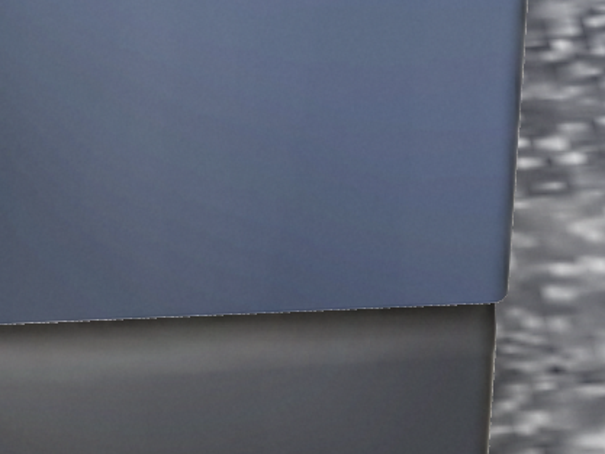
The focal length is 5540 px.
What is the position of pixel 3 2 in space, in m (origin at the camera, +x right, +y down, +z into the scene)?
(-0.028, -0.021, 0.519)

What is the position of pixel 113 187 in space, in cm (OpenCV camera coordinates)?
(-1.8, -0.4, 53.5)

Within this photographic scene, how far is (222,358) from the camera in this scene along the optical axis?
0.55 m

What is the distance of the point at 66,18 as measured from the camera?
521 millimetres

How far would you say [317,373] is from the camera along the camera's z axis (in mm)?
555

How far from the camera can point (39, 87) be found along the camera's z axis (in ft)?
1.73

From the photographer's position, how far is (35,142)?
0.53 metres

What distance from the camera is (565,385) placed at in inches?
23.62

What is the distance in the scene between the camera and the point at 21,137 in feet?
1.74

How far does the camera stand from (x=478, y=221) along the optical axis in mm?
543

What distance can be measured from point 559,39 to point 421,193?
0.11 metres

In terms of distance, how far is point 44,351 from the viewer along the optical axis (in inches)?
21.66

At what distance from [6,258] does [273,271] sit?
0.03 meters

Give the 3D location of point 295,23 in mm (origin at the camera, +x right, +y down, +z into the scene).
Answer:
(-1, -19, 524)
